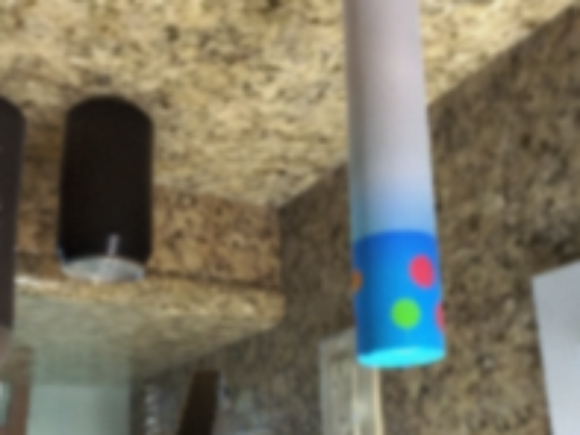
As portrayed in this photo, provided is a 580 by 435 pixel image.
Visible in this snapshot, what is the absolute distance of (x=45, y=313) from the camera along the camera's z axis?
0.582 m

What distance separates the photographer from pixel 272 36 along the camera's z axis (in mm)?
435

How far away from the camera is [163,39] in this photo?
1.424ft

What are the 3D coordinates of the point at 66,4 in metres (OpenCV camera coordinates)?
(-0.126, -0.117, 0.402)

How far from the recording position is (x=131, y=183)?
18.26 inches

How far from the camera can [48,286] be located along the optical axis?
532mm

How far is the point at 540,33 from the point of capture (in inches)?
17.08

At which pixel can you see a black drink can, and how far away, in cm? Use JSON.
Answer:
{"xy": [116, 239], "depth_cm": 44.4}

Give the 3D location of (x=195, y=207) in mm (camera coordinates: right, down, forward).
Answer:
(-87, -5, 636)

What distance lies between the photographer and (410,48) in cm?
29.8

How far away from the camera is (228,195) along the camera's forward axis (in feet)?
2.142
